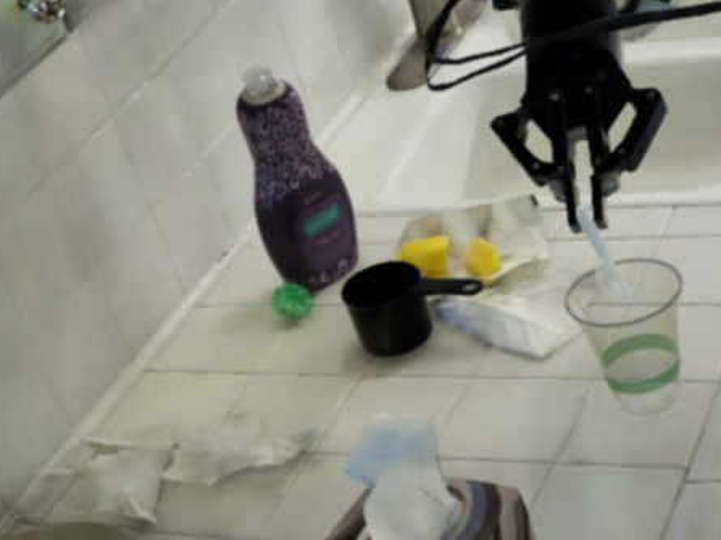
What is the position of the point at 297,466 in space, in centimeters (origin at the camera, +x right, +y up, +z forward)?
(-5.4, -16.9, 145.1)

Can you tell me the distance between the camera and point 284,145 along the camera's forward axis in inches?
63.88

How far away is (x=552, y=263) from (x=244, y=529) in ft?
1.371

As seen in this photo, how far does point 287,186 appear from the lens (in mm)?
1640

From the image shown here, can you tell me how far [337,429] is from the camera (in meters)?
1.481

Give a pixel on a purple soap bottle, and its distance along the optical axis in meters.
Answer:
(300,205), 1.652 meters

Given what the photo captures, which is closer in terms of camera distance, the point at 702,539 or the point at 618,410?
the point at 702,539

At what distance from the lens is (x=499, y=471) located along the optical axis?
1.366 metres

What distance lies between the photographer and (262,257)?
1793mm

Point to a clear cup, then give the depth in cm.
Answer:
[636, 378], 133.7 cm

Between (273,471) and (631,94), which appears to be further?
(273,471)

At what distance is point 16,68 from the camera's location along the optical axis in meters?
1.035

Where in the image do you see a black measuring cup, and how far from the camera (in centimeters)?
(373, 313), 152.4 centimeters

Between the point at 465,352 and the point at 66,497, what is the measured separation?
1.243 ft

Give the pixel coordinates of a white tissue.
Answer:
(405,445)

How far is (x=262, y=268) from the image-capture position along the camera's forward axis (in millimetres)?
1771

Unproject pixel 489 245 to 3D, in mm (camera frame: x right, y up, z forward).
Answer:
(123, 23, 1611)

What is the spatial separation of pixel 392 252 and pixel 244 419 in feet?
0.855

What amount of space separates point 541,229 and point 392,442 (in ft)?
1.880

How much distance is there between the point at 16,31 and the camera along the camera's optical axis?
1035mm

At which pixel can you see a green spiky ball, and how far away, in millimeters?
[289, 295], 1647 millimeters

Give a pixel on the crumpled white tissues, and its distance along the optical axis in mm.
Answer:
(239,440), 1498 mm

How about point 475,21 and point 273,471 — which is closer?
point 273,471
